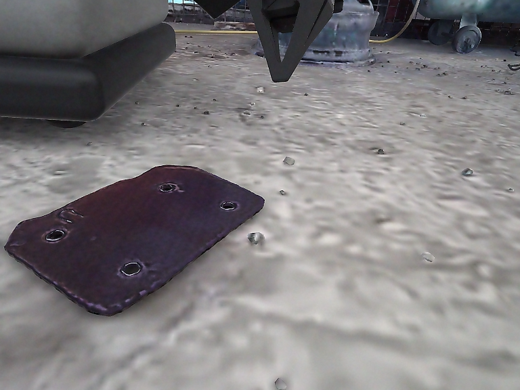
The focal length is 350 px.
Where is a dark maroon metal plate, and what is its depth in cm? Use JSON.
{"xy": [74, 261], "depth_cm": 27.5}
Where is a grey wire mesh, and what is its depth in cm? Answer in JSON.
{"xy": [380, 17], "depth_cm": 184.8}
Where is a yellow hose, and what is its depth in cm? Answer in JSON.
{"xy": [230, 31], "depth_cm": 156.9}
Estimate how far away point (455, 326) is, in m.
0.257
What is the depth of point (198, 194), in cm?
37.3
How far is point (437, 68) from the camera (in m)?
1.151
